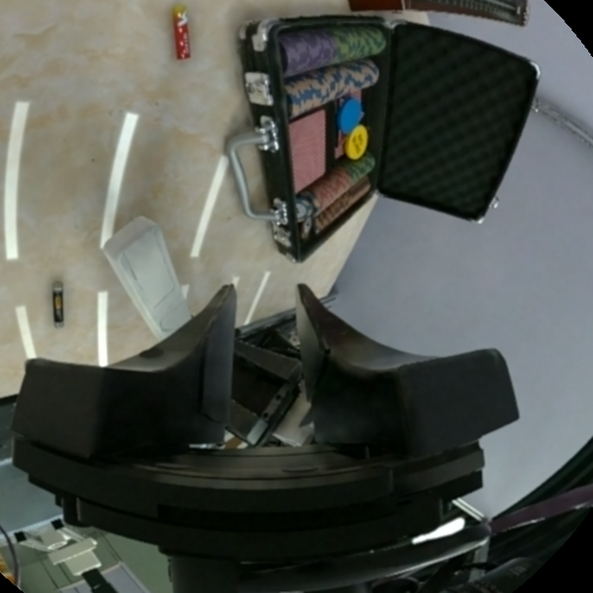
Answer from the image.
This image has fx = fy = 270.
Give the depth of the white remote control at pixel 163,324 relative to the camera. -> Roughly 20 cm.
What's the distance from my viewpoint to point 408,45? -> Roughly 22 cm.
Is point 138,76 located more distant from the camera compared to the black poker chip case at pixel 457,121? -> No.
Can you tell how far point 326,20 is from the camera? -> Roughly 14 cm.
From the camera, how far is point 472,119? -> Roughly 27 cm.
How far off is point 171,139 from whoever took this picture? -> Roughly 17 cm.
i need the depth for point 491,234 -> Roughly 52 cm.
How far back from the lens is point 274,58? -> Roughly 15 cm.
